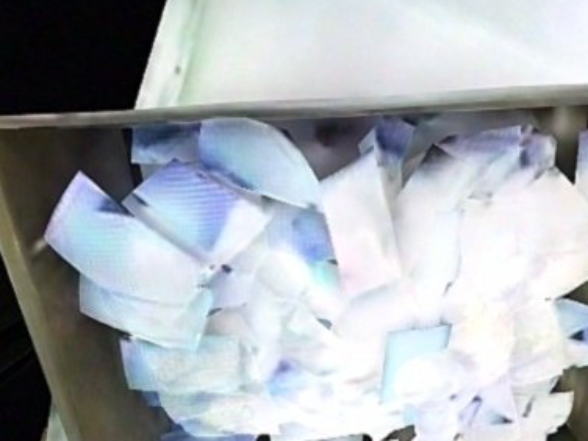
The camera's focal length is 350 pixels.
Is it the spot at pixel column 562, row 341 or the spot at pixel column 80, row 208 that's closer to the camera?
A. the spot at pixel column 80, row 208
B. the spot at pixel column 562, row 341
A.

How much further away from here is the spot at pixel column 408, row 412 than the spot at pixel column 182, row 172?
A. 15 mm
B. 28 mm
B.

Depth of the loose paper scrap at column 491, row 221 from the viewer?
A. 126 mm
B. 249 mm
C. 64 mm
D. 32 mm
A.

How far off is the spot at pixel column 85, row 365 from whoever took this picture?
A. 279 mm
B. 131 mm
B.

